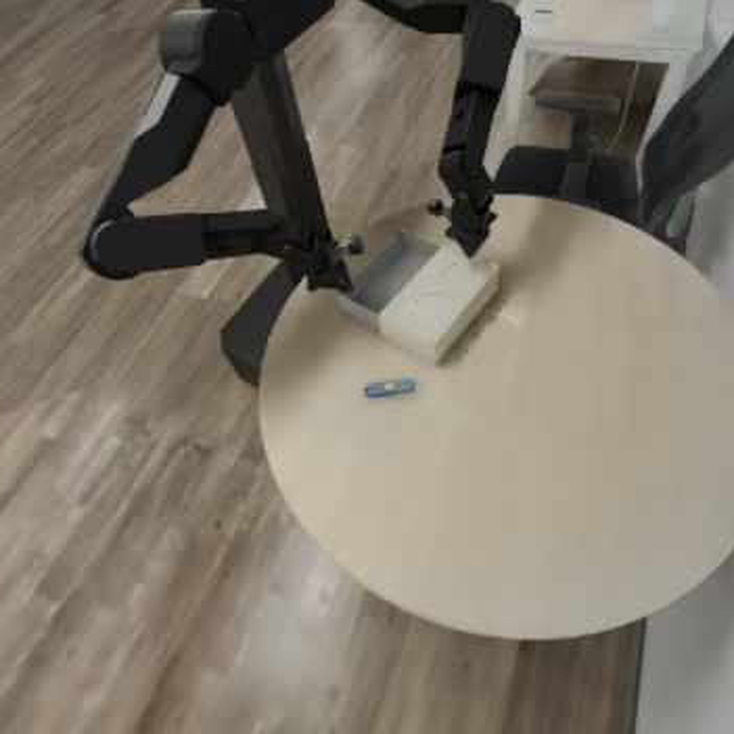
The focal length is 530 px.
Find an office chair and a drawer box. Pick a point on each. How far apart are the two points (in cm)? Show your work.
Office chair: at (697, 132), depth ≈ 146.9 cm
Drawer box: at (436, 306), depth ≈ 111.3 cm
Offset in the image plane ≈ 91.8 cm
Depth offset = 146.9 − 111.3 = 35.6 cm
Straight-line distance = √(offset in the image plane² + depth offset²) = √(91.8² + 35.6²) = 98.5 cm
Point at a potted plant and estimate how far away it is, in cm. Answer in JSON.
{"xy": [668, 15], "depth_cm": 167.9}
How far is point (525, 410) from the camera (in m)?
1.028
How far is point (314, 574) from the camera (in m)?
1.600
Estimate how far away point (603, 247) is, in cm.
123.9
